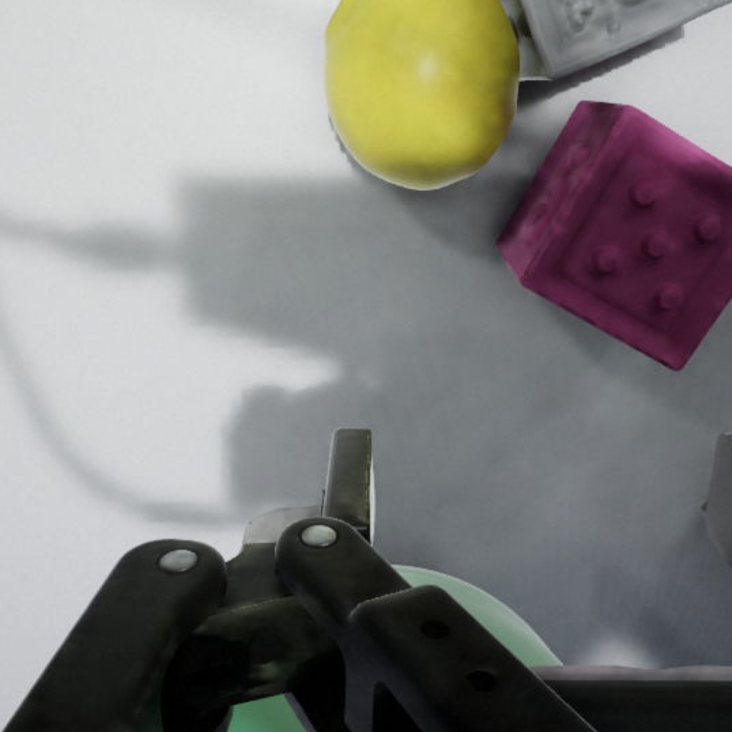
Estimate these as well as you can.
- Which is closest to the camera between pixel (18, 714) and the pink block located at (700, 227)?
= pixel (18, 714)
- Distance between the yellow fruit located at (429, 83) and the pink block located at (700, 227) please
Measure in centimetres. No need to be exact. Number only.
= 8
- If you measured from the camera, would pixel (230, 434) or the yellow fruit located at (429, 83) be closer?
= yellow fruit located at (429, 83)
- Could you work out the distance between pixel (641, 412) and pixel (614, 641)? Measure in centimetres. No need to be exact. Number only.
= 10
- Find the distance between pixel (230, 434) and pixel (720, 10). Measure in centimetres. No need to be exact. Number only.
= 21
